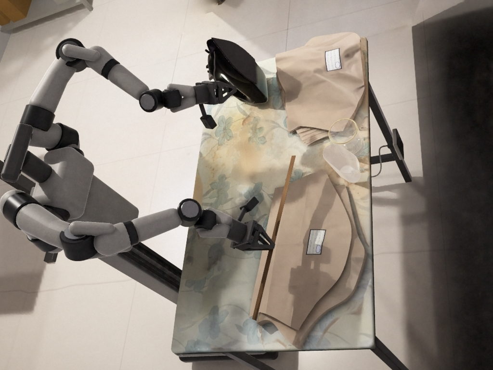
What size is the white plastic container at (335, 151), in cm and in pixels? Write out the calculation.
Real span ≈ 13.9 cm
Edges: (327, 145), (360, 178)
Apparent span = √((360 − 327)² + (178 − 145)²) = 47 px
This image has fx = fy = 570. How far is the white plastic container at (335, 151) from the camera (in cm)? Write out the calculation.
Depth = focal length × real span ÷ apparent span = 570 × 13.9 ÷ 47 = 168.6 cm
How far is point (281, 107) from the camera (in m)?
2.00
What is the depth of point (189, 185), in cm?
326.8
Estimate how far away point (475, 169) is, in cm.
254.4
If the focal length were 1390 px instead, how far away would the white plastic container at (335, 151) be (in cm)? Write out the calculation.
Depth = focal length × real span ÷ apparent span = 1390 × 13.9 ÷ 47 = 411.1 cm
